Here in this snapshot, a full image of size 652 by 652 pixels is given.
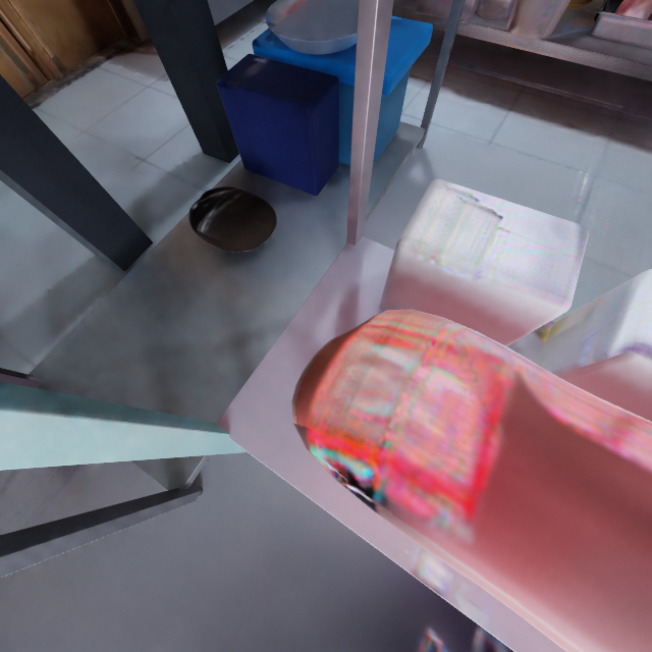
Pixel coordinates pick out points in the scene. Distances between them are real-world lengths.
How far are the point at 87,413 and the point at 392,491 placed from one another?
22.7 centimetres

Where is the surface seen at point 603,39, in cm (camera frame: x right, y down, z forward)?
(109.9, -113.5, 109.3)

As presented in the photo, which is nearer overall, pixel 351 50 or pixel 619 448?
pixel 619 448

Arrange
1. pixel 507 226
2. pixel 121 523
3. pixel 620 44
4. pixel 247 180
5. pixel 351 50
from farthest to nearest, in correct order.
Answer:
1. pixel 620 44
2. pixel 247 180
3. pixel 351 50
4. pixel 121 523
5. pixel 507 226

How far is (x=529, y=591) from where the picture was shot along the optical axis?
20.1 centimetres

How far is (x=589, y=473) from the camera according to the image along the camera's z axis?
22.4cm

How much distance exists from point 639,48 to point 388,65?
1.164 metres

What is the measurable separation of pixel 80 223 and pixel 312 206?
0.664m

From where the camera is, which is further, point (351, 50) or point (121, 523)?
point (351, 50)

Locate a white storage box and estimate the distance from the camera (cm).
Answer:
(464, 238), 31.5 cm

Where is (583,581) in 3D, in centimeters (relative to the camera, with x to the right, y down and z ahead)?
(18.4, 18.3, 19.8)

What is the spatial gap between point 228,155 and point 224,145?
0.042 meters

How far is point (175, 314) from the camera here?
0.771 meters

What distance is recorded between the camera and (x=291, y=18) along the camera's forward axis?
2.403 ft

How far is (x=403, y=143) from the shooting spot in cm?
101.9

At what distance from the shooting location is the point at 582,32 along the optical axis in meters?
1.121

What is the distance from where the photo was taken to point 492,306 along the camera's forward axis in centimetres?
32.6

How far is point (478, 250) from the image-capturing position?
0.308m
